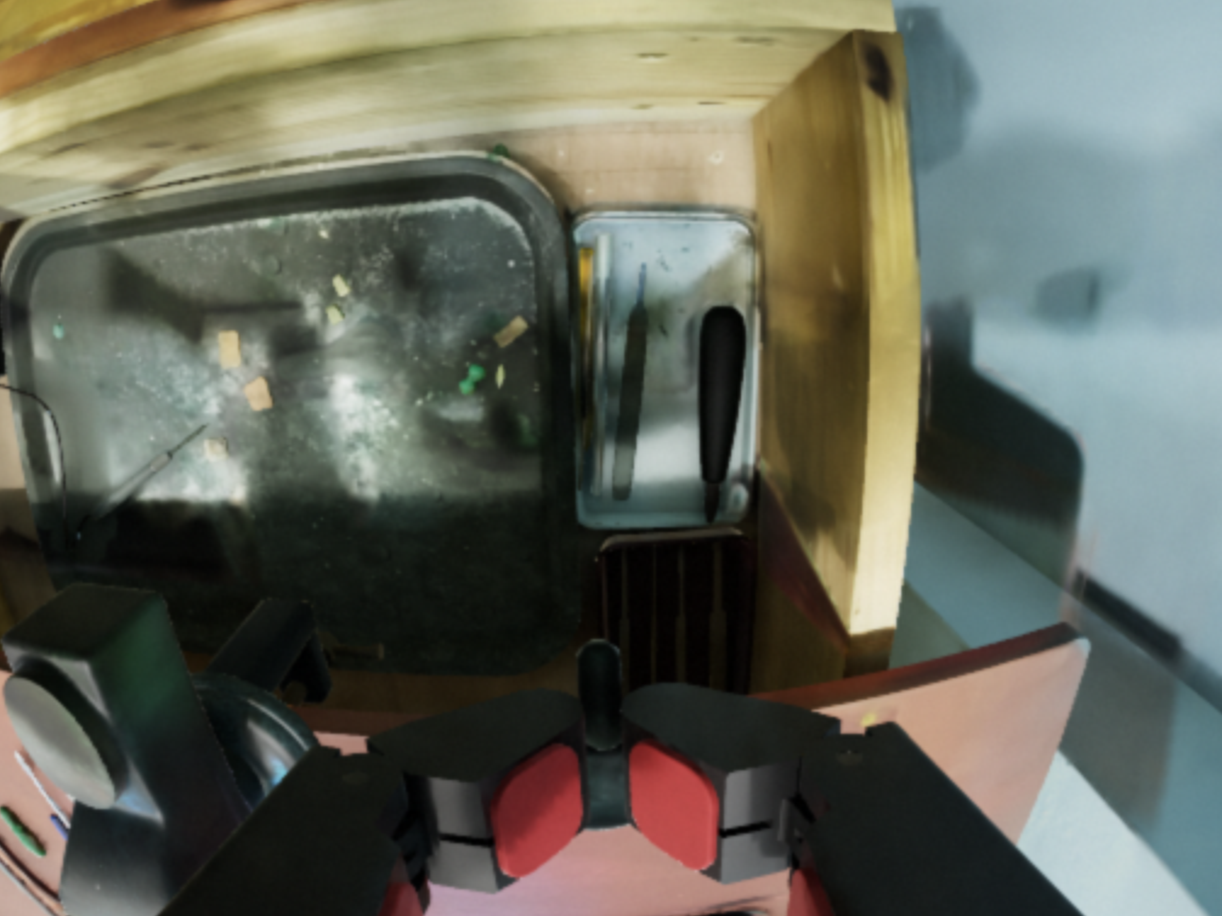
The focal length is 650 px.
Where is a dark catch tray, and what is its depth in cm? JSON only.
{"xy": [139, 292], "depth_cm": 36.0}
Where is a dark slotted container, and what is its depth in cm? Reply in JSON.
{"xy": [611, 560], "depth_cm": 39.5}
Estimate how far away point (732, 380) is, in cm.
36.3
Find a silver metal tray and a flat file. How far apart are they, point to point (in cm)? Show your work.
Silver metal tray: at (686, 261), depth ≈ 37.1 cm
Flat file: at (625, 462), depth ≈ 38.3 cm
Offset in the image plane ≈ 12.3 cm
Depth offset = 38.3 − 37.1 = 1.2 cm
Total distance = √(offset in the image plane² + depth offset²) = √(12.3² + 1.2²) = 12.4 cm
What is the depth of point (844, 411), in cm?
25.5
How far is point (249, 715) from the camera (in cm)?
18.9
